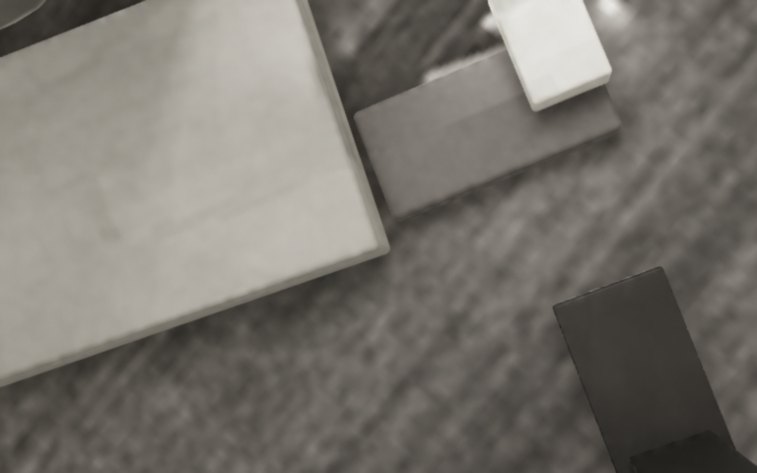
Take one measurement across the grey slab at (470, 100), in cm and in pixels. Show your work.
Real size ≈ 15.8 cm
Opposite edges: (363, 144), (602, 47)
Size in pixels = √((602 - 363)² + (144 - 47)²) = 258 px
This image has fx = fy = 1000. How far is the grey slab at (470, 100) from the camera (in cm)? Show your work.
Depth = focal length × real size / size in pixels = 1000 × 15.8 / 258 = 61.2 cm
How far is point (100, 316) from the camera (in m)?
0.63
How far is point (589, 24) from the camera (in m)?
0.59
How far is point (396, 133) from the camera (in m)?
0.64
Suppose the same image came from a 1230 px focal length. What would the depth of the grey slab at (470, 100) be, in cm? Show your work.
Depth = focal length × real size / size in pixels = 1230 × 15.8 / 258 = 75.3 cm
